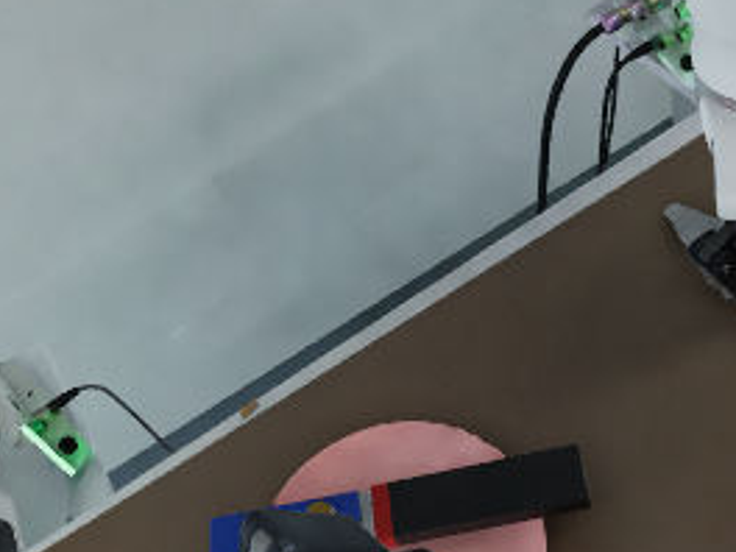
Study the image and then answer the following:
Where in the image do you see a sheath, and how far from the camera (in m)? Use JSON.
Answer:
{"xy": [522, 483], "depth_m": 0.731}

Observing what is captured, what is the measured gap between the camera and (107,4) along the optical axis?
4.203 ft

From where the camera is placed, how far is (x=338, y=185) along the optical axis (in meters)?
1.63

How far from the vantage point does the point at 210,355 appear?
174.1 cm

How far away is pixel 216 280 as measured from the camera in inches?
64.64

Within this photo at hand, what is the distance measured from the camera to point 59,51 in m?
1.29

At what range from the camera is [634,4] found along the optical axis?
1.09 m

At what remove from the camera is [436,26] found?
5.010ft

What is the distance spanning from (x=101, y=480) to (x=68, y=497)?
31 mm

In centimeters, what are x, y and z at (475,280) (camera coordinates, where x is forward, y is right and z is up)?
(88.4, 8.2, -0.3)

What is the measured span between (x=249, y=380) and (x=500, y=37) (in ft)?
2.15

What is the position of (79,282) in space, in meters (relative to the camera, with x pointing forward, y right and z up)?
(1.525, -0.377, -0.010)

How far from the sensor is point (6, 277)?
146.2cm
